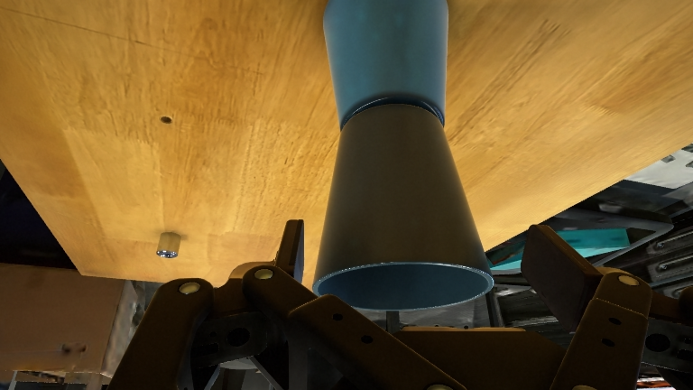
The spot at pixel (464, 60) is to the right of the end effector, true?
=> yes
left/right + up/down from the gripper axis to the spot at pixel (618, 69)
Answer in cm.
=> Move 17.0 cm to the right and 5.3 cm up.
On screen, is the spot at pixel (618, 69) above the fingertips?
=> Yes.
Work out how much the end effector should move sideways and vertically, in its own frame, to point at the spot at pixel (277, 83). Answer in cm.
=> The alignment correction needed for the spot at pixel (277, 83) in the gripper frame is 7.5 cm to the left and 4.2 cm up.
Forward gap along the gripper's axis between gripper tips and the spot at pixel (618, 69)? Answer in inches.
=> Roughly 5.8 in ahead of the tips.
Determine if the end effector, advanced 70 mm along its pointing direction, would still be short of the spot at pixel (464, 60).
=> yes
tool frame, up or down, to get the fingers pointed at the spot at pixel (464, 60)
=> For pointing at the spot at pixel (464, 60), the required vertical shift in the end effector's frame is up.
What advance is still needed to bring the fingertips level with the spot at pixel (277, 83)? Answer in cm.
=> Roughly 16.0 cm ahead of the tips.
